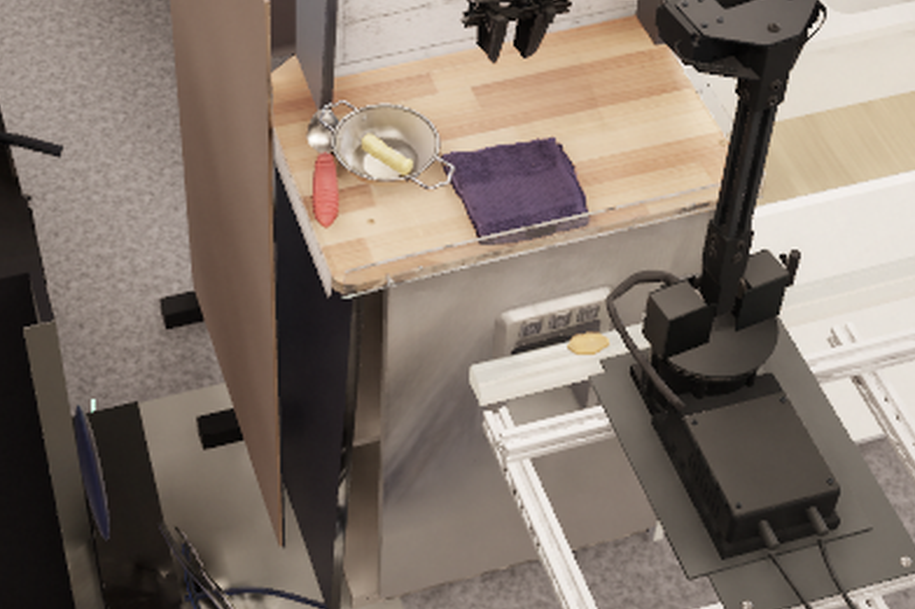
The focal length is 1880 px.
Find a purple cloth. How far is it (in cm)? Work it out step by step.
Location: (496, 178)
Edges: (458, 196), (574, 170)
Span in the image = sqrt((574 - 458)**2 + (196 - 170)**2) = 119 px
Real span ~ 10.7 cm
Depth = focal length * real span / span in the image = 1880 * 10.7 / 119 = 169.0 cm
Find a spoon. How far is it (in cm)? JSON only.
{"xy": [316, 131], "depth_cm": 173.0}
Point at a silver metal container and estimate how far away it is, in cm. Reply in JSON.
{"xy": [390, 122], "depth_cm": 172.1}
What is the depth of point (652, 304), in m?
1.42
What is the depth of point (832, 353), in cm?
155.6
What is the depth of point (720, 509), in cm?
139.6
